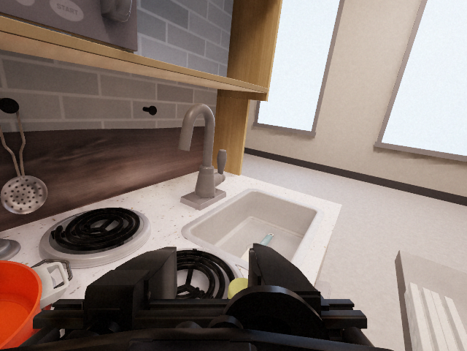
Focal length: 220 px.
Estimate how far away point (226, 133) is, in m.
0.632
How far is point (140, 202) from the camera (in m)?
0.422
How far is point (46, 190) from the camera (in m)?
0.321
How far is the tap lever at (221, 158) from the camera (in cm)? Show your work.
True size ≈ 5.5 cm
Endpoints: (221, 149), (221, 173)
Size in pixels = 173 - 149 = 24 px
Distance = focal length × true size / size in pixels = 220 × 5.5 / 24 = 50.4 cm
